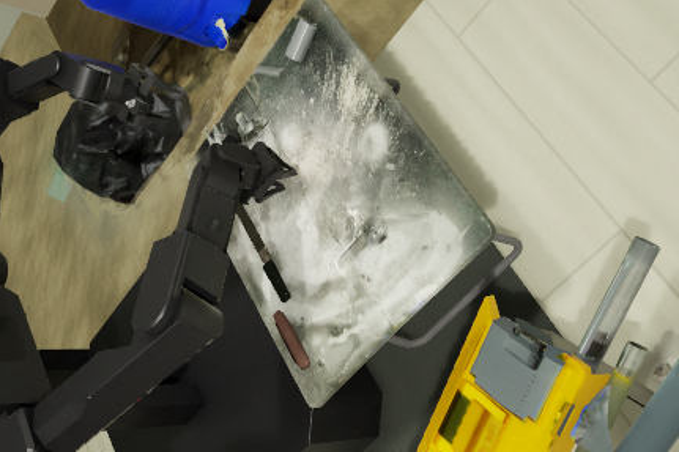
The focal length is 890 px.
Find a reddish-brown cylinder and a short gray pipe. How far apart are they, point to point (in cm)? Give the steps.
Reddish-brown cylinder: pixel (303, 361), depth: about 160.1 cm
Short gray pipe: pixel (619, 378), depth: about 133.9 cm
Offset across the image: about 46.6 cm
Depth offset = 160.1 - 133.9 = 26.2 cm
Total distance = sqrt(offset across the image^2 + depth offset^2) = sqrt(46.6^2 + 26.2^2) = 53.5 cm
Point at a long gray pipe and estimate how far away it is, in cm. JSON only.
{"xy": [623, 292], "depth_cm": 134.3}
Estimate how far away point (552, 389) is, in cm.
136.5
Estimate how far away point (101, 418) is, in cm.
136.7
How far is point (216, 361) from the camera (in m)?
1.889
